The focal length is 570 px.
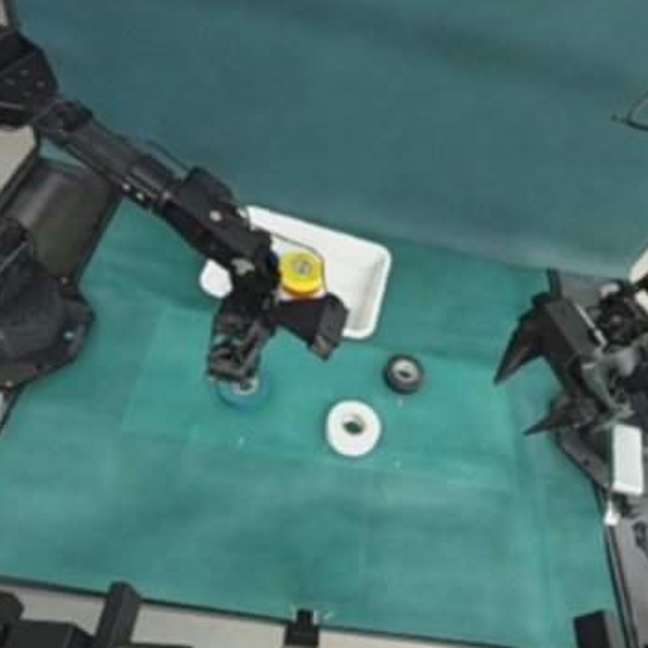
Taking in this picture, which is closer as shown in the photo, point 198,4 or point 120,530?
point 120,530

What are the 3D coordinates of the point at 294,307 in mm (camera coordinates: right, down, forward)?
(-33, -20, 666)

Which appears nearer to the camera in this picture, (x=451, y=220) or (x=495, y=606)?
(x=495, y=606)

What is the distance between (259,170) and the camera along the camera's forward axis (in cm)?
107.9

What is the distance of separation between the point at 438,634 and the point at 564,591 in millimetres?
197

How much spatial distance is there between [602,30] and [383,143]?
383 mm

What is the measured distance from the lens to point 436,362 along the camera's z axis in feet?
3.134

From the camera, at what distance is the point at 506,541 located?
0.805m

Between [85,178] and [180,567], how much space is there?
0.745 metres

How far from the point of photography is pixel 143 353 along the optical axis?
870 mm

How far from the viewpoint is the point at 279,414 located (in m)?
0.847

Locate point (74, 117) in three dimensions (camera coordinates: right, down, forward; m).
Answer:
(-0.234, -0.195, 0.550)

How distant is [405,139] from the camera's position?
3.291 ft

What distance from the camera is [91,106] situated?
1016mm

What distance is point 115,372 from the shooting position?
33.34 inches

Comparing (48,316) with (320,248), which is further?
(320,248)

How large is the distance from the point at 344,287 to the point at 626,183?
55.5 centimetres
